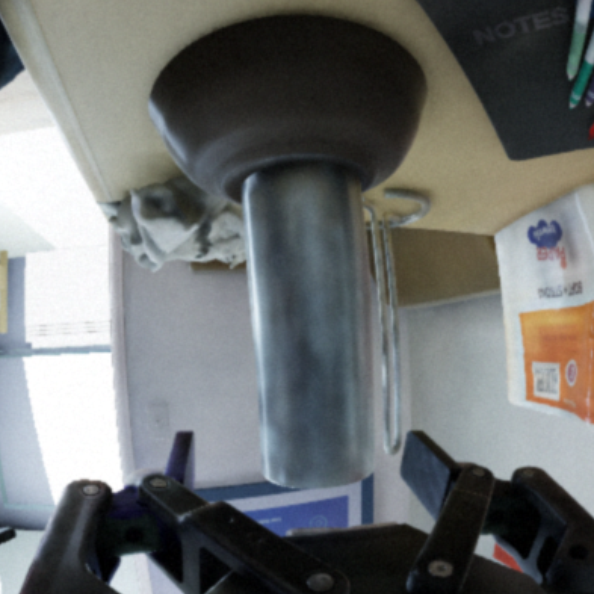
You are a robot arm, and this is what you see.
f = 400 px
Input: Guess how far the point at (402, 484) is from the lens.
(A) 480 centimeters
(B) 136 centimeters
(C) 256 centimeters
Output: (B)
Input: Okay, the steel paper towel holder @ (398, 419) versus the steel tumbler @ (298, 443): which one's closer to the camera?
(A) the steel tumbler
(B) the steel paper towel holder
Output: (A)
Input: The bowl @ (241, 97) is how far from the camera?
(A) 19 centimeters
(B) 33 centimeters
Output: (A)
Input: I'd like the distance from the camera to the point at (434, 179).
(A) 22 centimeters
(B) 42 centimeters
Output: (B)
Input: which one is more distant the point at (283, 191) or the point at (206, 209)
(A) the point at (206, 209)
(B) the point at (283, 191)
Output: (A)
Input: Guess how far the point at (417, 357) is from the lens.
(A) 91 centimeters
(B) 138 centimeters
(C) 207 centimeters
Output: (B)
